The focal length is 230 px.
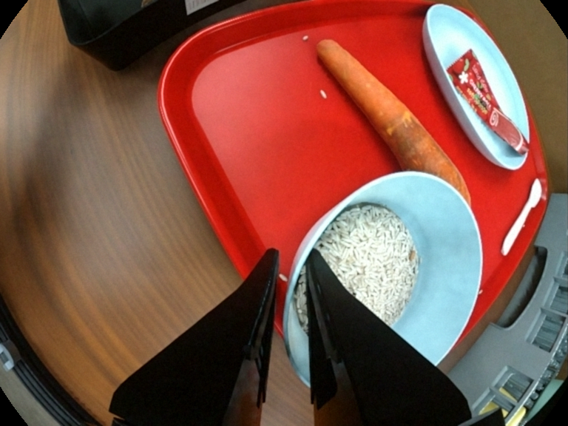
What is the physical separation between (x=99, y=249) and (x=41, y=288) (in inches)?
3.33

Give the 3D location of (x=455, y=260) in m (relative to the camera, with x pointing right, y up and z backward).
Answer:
(0.107, -0.030, -0.114)

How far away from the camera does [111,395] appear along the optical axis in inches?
4.36

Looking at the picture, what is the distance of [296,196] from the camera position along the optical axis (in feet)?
0.416

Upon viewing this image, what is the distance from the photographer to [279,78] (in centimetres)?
12.3

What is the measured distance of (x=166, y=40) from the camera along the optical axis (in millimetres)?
111

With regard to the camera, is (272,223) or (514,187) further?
(514,187)

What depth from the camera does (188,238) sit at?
4.81 inches

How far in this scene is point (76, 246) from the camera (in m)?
0.108

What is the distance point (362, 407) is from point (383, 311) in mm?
114

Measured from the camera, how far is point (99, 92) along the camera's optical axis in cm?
10.7

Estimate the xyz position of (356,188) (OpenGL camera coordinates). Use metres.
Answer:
(0.044, 0.015, -0.133)

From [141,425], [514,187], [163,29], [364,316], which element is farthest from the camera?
[514,187]

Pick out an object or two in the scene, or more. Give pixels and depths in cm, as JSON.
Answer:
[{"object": "orange carrot", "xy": [364, 91], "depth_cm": 11.5}, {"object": "light blue bowl", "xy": [442, 314], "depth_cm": 11.3}, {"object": "red snack wrapper", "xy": [474, 92], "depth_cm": 14.2}]

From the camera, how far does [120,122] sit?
0.112 meters

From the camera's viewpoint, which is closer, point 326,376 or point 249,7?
point 326,376

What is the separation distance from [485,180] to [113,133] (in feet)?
0.996

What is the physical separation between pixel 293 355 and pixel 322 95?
13.9 centimetres
